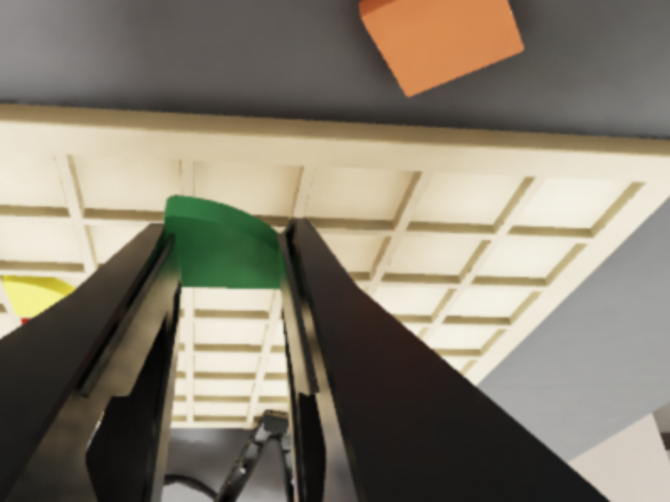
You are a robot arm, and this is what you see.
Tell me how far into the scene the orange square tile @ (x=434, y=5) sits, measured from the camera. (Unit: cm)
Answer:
About 12 centimeters.
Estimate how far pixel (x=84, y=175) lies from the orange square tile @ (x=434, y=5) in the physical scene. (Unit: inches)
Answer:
About 4 inches.
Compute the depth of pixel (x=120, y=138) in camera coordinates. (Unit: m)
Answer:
About 0.14 meters.
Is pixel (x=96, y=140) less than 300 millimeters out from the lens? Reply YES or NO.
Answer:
YES.
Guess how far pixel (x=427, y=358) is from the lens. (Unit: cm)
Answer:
About 7 centimeters.
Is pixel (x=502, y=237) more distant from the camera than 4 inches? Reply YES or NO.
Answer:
YES.
